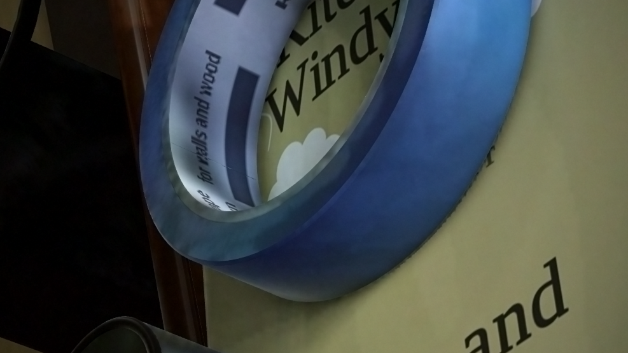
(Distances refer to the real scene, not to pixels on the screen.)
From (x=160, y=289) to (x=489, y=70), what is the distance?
15.2 centimetres

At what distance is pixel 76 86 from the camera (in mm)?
906

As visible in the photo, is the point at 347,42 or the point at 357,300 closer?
the point at 357,300

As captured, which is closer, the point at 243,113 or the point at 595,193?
the point at 595,193

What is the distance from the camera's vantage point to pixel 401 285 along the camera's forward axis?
18.23 inches

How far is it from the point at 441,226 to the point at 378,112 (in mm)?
28

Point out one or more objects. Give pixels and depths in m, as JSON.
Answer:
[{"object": "blue tape roll", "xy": [392, 205], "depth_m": 0.454}]

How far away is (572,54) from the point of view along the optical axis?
44.9 cm

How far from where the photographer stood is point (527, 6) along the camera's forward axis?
46.1 cm

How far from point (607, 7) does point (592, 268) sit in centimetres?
5.2

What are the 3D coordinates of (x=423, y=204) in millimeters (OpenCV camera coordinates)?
(20, 5, 456)

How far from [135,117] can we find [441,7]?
18.7 centimetres

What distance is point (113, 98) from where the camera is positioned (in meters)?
0.916

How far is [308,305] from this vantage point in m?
0.485

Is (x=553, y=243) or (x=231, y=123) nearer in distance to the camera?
(x=553, y=243)

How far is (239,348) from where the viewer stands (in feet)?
1.662

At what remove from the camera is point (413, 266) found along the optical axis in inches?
18.20

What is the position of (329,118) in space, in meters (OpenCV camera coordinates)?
(0.003, -0.012, 0.502)
